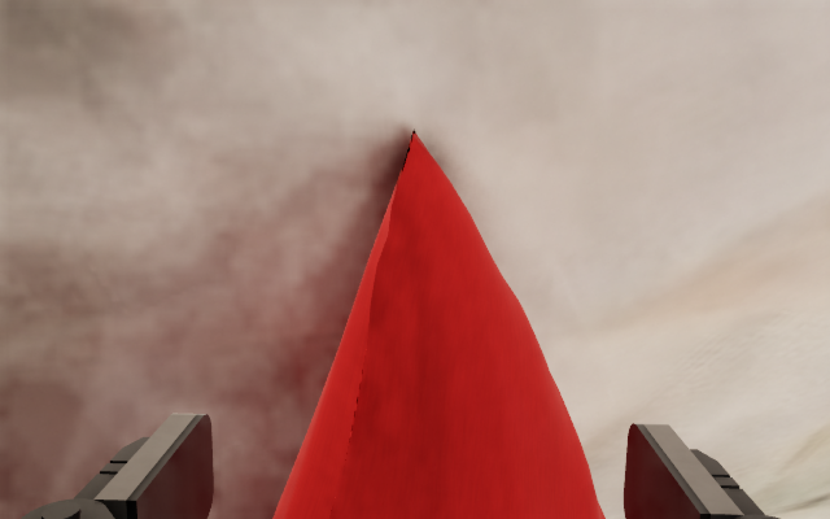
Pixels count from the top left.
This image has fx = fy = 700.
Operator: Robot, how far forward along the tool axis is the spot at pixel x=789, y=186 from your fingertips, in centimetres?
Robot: about 10.5 centimetres
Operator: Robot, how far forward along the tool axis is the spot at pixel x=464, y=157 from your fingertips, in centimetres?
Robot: about 6.7 centimetres
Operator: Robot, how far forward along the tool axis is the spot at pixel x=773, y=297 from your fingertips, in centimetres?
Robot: about 15.1 centimetres
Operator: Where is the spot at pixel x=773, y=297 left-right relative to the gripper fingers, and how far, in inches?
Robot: 5.9 inches to the right
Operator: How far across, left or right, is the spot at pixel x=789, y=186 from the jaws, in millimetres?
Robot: 128 millimetres to the right
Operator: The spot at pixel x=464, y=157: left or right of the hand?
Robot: right
